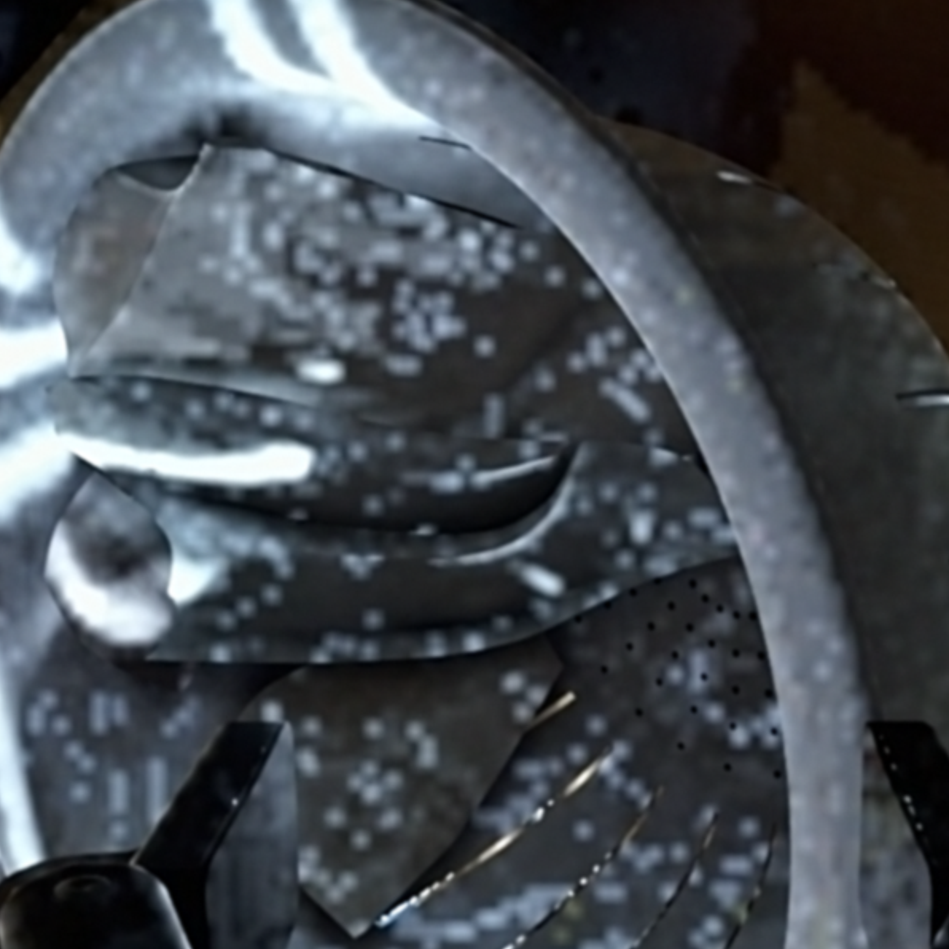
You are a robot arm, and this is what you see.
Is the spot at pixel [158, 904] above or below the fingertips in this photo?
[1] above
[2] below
2
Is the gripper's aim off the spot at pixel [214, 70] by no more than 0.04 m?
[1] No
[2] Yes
1
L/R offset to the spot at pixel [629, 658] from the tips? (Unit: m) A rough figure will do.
0.01 m to the right
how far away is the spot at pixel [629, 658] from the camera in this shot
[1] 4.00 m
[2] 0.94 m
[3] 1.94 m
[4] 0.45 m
4
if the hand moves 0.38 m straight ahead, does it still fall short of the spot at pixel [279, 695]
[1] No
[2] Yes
1
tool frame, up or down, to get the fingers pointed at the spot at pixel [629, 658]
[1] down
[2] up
1
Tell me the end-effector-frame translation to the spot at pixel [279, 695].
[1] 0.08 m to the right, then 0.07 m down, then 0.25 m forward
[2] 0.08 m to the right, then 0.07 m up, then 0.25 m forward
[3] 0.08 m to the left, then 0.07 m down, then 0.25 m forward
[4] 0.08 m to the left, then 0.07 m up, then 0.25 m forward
3
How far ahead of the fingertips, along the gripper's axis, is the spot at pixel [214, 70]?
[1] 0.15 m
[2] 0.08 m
1
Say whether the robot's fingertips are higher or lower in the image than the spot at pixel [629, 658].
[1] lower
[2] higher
1
